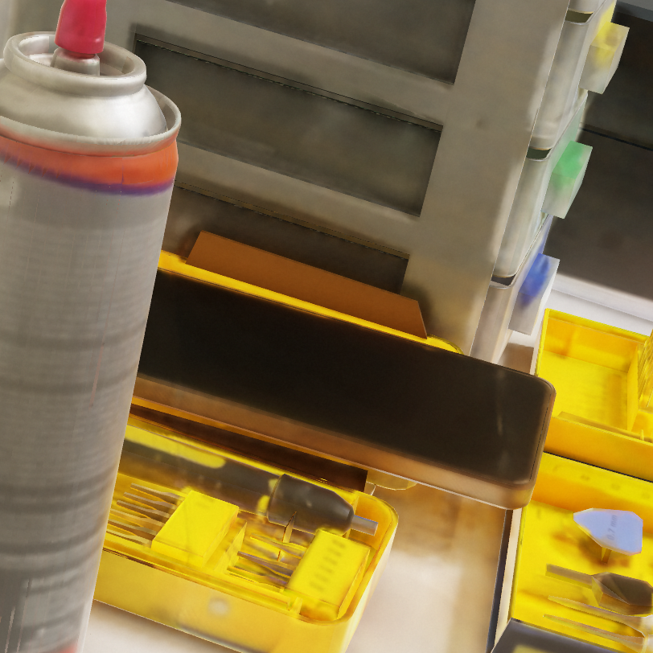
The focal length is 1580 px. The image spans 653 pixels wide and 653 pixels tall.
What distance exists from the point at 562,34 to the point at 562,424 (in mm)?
149

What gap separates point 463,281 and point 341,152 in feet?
0.23

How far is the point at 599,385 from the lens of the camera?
68.5cm

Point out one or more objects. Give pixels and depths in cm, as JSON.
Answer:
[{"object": "black slab", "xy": [319, 395], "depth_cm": 55.4}]

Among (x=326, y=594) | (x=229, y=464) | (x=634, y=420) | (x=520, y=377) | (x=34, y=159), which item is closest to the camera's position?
(x=34, y=159)

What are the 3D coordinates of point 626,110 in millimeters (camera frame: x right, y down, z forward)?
(141, -102, 738)

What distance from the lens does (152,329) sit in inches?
22.52

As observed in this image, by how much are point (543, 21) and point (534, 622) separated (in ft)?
0.71

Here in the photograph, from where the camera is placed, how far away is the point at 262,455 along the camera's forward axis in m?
0.54

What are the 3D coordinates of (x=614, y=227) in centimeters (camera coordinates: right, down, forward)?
(14.0, -4.8, 76.1)

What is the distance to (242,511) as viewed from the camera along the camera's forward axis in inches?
21.03

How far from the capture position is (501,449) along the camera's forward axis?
546mm

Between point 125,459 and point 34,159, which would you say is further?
point 125,459

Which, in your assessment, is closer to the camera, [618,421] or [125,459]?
[125,459]

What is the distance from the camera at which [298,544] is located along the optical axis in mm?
523

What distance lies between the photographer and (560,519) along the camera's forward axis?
0.57 m

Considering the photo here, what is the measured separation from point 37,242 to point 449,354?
0.28 m

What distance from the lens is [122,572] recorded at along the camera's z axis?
46.8cm
